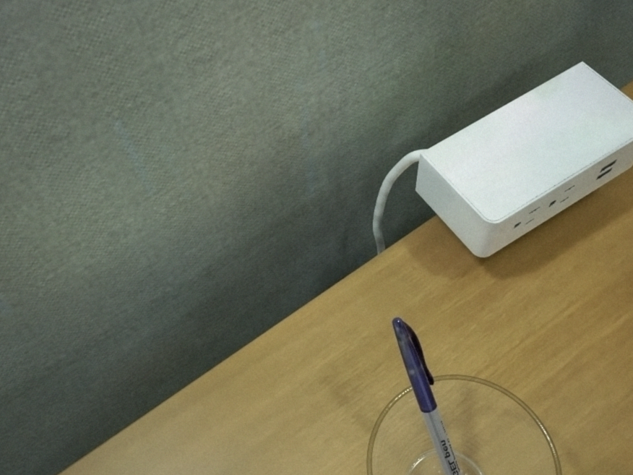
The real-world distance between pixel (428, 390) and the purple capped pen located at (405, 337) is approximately 3.4 centimeters.
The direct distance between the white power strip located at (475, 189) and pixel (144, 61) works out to 21.2 centimeters.
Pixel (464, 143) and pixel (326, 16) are 12.1 centimeters apart.
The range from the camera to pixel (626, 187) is 50.0 centimeters.
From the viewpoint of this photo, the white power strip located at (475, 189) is 40.7 centimeters away.
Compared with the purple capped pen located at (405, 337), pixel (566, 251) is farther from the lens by 14.5 centimeters.
